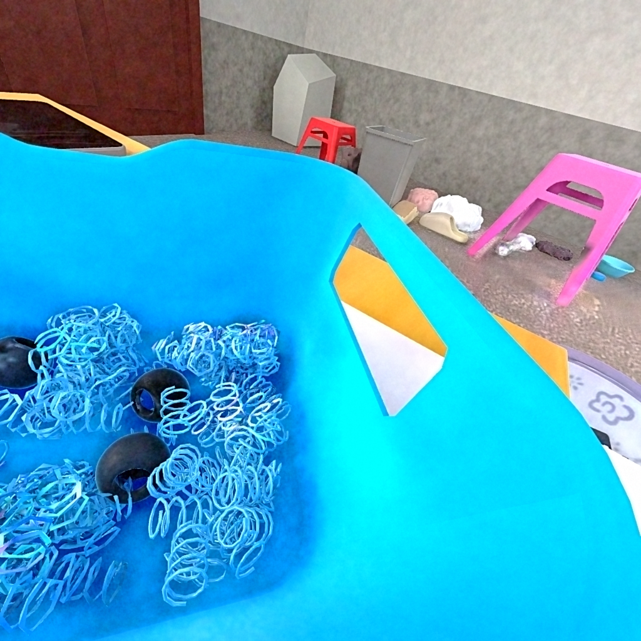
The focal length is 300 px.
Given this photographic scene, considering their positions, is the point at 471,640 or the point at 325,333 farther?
the point at 325,333

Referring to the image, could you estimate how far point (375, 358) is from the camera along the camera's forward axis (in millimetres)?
132

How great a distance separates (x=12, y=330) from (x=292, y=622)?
116mm

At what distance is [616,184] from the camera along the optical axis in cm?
105.4

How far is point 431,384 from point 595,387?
2.064 ft

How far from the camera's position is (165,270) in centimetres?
10.0

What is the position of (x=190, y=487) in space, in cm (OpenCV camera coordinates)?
(-3.4, 4.4, 7.9)

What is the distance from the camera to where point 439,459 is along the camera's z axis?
0.147 ft

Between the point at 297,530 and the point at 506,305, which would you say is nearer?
the point at 297,530

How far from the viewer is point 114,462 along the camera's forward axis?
6.6cm

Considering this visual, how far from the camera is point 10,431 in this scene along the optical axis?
0.265 ft

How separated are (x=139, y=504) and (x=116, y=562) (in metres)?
0.01

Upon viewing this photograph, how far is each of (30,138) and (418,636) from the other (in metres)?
0.35

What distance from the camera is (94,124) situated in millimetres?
323

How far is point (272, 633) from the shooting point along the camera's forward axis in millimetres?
37

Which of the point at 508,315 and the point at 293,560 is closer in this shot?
the point at 293,560

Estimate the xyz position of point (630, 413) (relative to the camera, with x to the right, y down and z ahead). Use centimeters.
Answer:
(47.9, 14.4, 46.9)

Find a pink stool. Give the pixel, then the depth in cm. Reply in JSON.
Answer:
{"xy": [601, 179], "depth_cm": 107.8}
